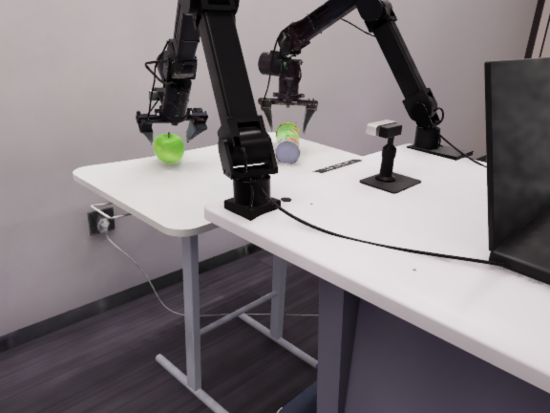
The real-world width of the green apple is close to 7.8 centimetres.
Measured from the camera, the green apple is 119.5 centimetres away.
